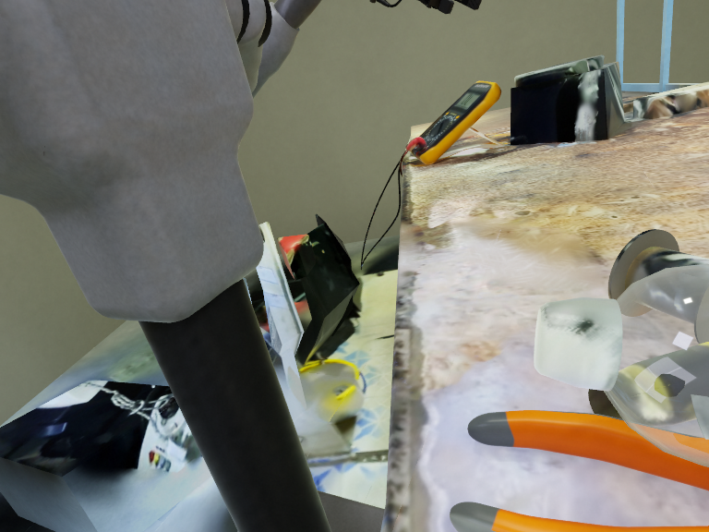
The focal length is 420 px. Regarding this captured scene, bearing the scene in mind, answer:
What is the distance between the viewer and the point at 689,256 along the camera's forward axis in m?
0.213

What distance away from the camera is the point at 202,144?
1.387 feet

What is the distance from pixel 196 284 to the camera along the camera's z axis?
42.4cm

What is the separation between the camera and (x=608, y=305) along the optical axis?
5.54 inches

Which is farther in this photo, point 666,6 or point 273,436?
point 666,6

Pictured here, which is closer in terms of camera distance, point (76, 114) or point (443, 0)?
point (76, 114)

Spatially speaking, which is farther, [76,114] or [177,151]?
[177,151]

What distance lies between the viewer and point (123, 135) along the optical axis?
339 millimetres

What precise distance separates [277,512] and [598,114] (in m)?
0.781

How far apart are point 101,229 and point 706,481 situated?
0.438 m

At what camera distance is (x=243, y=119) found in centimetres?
46.9

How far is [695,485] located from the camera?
14.5cm

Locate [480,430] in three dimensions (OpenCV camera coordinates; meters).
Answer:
(0.055, 0.071, 0.180)

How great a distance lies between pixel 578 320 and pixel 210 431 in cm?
49.2

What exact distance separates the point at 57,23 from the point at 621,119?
2.799 ft

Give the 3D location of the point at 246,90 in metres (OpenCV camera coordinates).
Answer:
(-0.121, -0.197, 0.466)

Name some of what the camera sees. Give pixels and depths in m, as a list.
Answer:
- blue metal grille (666,9): 0.916 m
- yellow multimeter (435,135): 0.814 m

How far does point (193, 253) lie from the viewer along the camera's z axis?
0.421 meters
